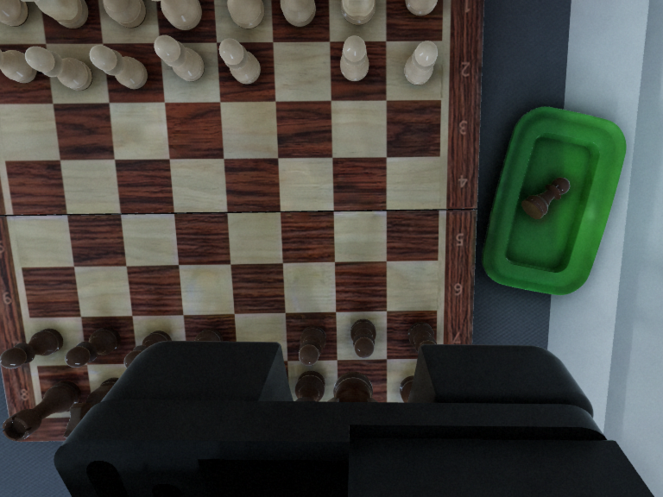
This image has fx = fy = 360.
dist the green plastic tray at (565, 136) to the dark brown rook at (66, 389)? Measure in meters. about 0.336 metres
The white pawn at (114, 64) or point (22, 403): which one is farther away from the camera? point (22, 403)
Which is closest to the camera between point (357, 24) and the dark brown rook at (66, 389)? point (357, 24)
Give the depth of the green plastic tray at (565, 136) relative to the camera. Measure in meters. about 0.210 metres
